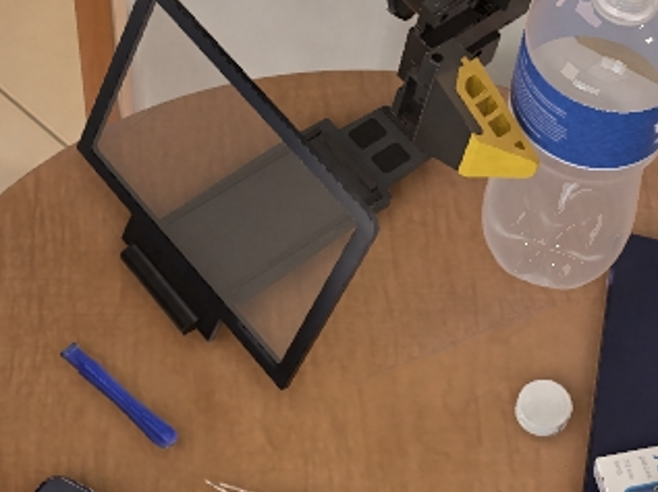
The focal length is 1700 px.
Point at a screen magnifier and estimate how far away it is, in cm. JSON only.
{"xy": [179, 121], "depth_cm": 90.9}
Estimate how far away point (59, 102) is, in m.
1.95
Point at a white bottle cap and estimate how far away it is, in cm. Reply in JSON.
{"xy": [549, 412], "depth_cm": 93.8}
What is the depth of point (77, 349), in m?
0.93
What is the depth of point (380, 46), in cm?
121.9
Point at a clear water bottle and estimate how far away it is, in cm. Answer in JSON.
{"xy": [617, 46], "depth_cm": 80.3}
